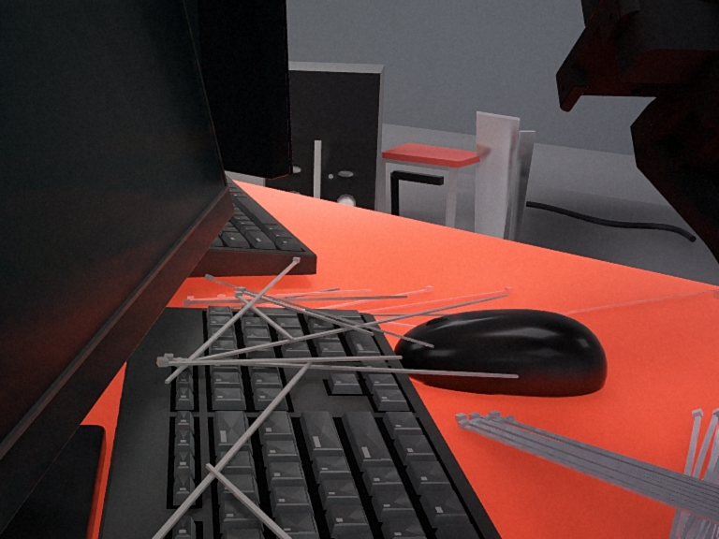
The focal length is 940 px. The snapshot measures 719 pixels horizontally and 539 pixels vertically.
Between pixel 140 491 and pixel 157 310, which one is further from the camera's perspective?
pixel 157 310

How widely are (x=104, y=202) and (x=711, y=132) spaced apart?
206mm

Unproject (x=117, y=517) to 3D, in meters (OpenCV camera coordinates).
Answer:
(-0.081, 0.084, 0.317)

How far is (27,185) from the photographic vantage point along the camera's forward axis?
10.50 inches

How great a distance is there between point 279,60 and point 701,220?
30.0 centimetres

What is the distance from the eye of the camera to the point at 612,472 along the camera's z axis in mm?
367

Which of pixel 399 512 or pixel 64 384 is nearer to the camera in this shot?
pixel 64 384

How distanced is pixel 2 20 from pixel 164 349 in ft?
0.75

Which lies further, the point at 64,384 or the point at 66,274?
the point at 66,274

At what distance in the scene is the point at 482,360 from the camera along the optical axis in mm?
483

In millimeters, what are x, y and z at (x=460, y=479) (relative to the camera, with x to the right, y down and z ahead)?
(39, 82, 368)

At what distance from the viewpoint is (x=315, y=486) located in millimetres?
351

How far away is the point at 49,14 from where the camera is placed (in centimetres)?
30.7

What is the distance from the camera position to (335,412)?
1.369 feet

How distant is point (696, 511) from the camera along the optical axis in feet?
1.06

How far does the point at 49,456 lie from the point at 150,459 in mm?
113

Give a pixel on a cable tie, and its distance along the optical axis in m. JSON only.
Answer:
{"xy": [279, 399], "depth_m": 0.405}

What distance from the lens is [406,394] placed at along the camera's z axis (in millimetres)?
445
